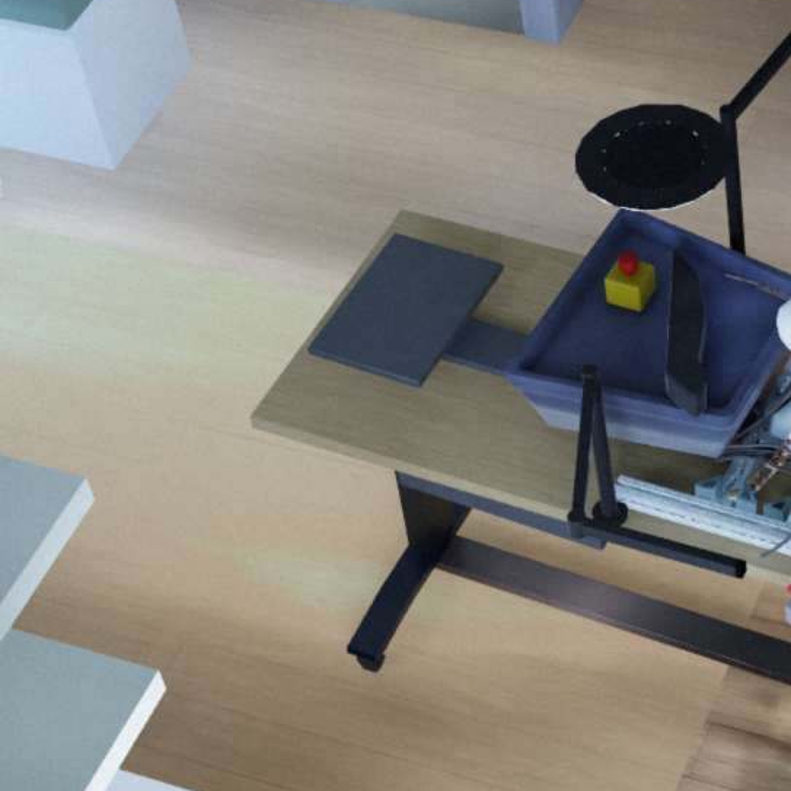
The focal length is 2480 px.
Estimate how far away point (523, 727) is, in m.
4.980
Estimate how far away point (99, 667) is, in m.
2.920
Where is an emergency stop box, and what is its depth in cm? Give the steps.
Pixel: (622, 287)
Edge pixels: (617, 305), (643, 262)
Size in the image = √((643 - 617)² + (305 - 262)²) = 50 px
Actual size ≈ 9.1 cm
Distance = focal length · actual size / size in the image = 2480 · 9.1 / 50 = 451.4 cm
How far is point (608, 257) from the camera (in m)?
4.537
